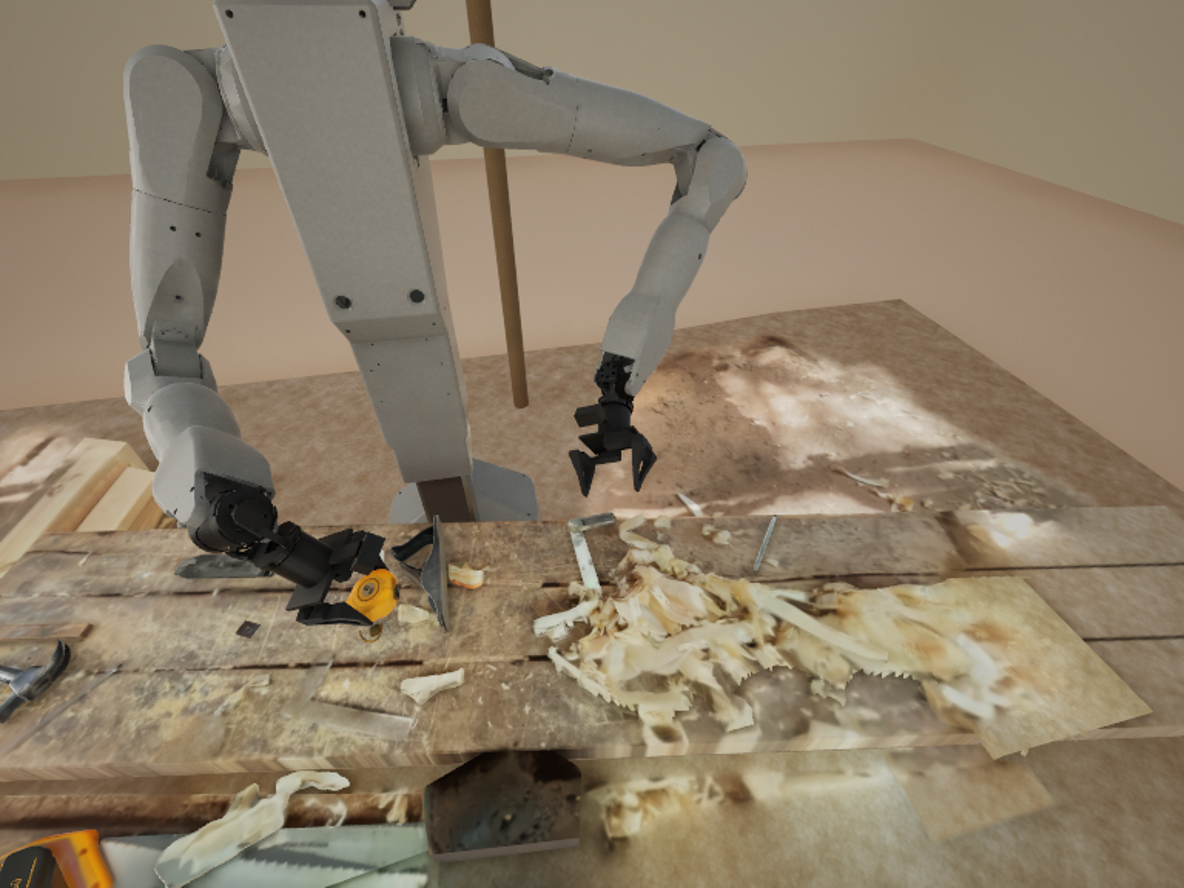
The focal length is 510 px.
- Along the viewing direction, how far away is the wood shaving at (250, 817) (cm)? Tell me briefly.
- Estimated at 64.9cm.
- Tell me how far into the scene the dark block sits, measured from the camera. I need it in cm. Tell me briefly.
- Looks like 64.2cm.
- What is the true length of the dark block, not its size in pixels (cm)? Tell me briefly.
- 19.9cm end to end.
- Give the 3D distance separating the wood shaving at (250, 817) and the dark block at (544, 817). I need it in cm. Tell me briefly.
- Approximately 37.7cm.
